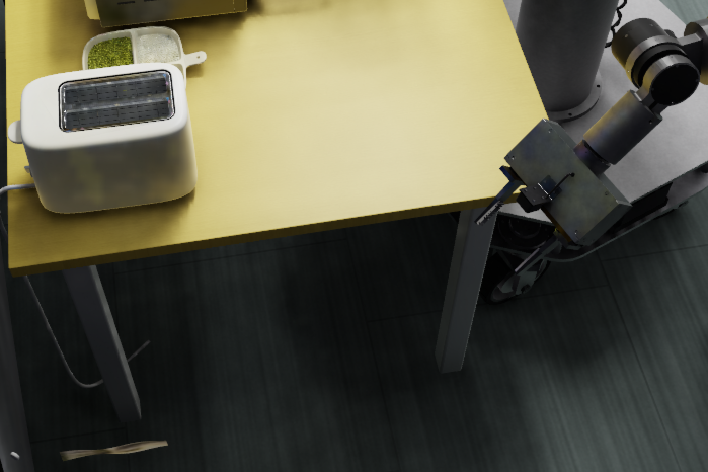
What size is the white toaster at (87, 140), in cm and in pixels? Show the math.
True span ≈ 21.9 cm
Endpoints: (24, 148), (191, 127)
Span in pixels = sqrt((191 - 24)^2 + (148 - 127)^2) = 168 px
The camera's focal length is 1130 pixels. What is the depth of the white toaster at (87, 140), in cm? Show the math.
Distance = focal length * true span / span in pixels = 1130 * 21.9 / 168 = 147.3 cm
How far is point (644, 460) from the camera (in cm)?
207.3
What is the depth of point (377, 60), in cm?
172.7
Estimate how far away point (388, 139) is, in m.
1.637
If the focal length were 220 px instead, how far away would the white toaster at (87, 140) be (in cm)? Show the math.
Distance = focal length * true span / span in pixels = 220 * 21.9 / 168 = 28.7 cm
